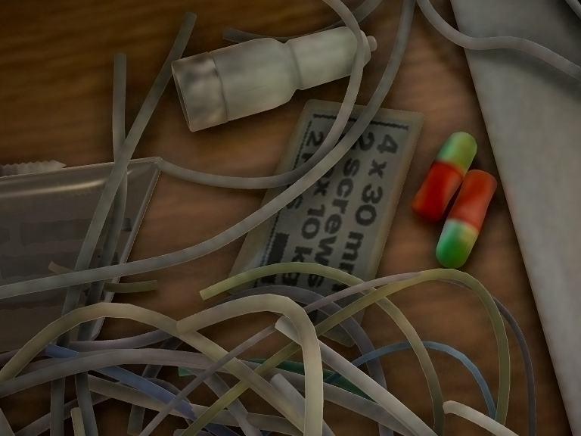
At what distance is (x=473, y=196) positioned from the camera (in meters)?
0.502

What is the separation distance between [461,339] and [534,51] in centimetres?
8.9

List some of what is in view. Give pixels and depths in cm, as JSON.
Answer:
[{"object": "small whitish stepped cylinder", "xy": [203, 85], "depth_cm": 50.4}]

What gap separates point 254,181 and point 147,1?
7.5 cm

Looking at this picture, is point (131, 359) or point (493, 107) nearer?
point (131, 359)

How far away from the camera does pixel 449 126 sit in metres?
0.521

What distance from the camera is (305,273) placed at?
0.500 meters

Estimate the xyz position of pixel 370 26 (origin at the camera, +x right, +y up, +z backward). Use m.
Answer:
(0.025, 0.061, -0.534)

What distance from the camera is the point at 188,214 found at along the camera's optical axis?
0.514m

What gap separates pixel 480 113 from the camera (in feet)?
1.712

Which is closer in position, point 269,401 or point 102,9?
point 269,401

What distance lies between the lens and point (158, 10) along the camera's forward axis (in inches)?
21.23

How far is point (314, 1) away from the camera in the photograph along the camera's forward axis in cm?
53.8

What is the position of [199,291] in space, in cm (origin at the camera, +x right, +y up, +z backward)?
(-2.7, -2.2, -49.3)

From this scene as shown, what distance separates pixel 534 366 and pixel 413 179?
68 mm

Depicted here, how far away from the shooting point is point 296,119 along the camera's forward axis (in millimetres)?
524

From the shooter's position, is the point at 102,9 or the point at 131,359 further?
the point at 102,9

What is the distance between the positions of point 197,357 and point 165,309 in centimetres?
3.9
